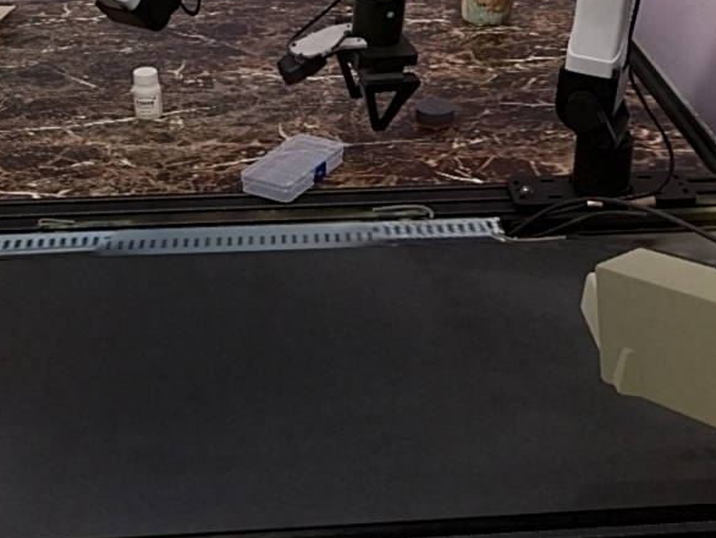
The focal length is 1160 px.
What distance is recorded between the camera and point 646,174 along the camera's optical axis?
1.295 metres

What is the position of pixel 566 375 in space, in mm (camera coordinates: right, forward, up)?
(176, 982, -90)

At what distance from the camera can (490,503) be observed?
33.42 inches

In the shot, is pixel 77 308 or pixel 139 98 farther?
pixel 139 98

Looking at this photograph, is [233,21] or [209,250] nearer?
[209,250]

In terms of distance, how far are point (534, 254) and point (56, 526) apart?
0.543m

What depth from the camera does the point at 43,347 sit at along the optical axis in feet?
3.354

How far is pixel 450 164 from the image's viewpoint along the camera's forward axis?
1346 millimetres

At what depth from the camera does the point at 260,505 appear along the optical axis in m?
0.849

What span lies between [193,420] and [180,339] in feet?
0.383

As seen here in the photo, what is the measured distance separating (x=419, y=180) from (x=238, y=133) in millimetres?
251

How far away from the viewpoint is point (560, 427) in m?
0.923

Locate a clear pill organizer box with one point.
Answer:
[312, 154]

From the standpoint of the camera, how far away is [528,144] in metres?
1.392

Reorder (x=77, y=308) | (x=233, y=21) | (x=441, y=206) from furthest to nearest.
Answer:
(x=233, y=21) → (x=441, y=206) → (x=77, y=308)

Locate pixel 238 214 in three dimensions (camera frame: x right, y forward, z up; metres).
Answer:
(-0.127, 1.241, 0.058)

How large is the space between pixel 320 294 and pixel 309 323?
5.0cm

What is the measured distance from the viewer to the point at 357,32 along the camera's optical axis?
4.174ft

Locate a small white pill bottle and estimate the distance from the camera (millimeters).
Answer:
(153, 103), 1446 millimeters
